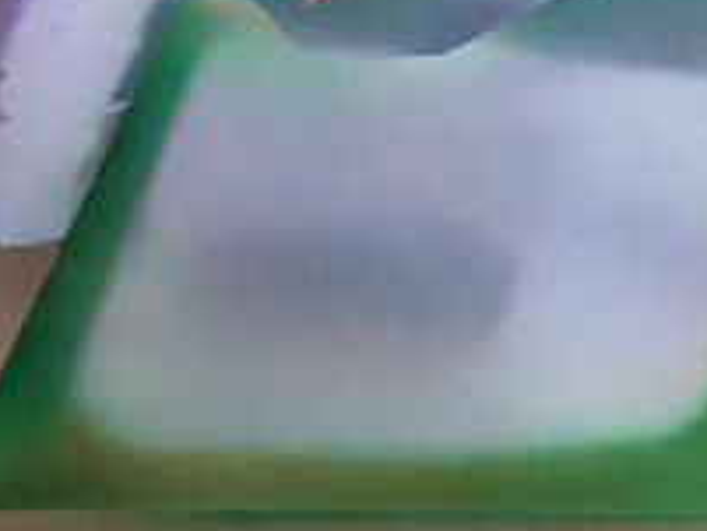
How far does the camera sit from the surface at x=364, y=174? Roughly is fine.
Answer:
It's 28 cm away.
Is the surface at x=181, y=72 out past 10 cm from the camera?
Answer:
Yes.
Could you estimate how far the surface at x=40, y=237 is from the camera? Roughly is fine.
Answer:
27 cm or so.
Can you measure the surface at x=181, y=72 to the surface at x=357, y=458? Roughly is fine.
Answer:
That's roughly 5 cm.
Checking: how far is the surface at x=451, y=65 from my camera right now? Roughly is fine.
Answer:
Around 29 cm.
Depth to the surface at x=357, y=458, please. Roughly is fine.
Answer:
About 25 cm.
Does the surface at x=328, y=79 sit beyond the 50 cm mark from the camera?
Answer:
No.
